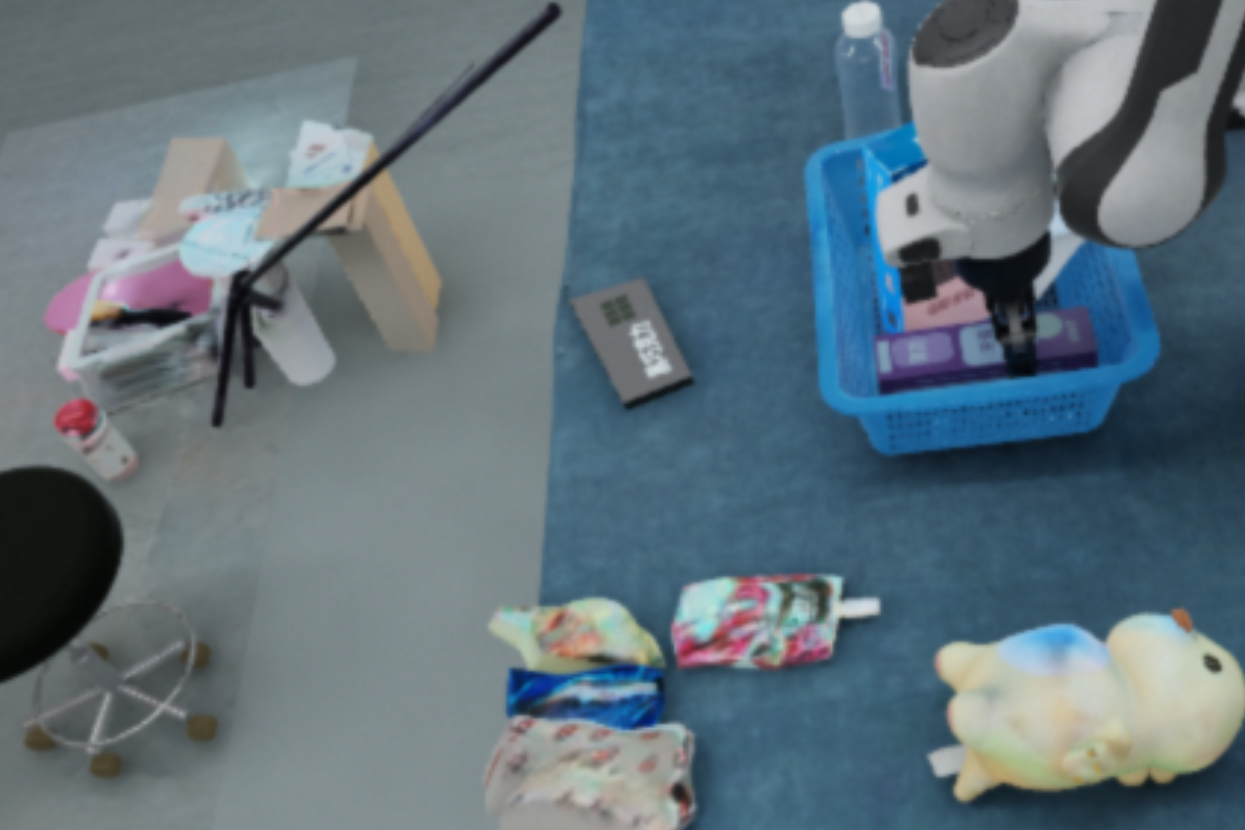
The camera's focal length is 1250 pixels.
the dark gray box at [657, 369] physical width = 76 millimeters.
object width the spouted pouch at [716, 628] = 79 millimeters.
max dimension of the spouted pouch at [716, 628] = 138 millimeters.
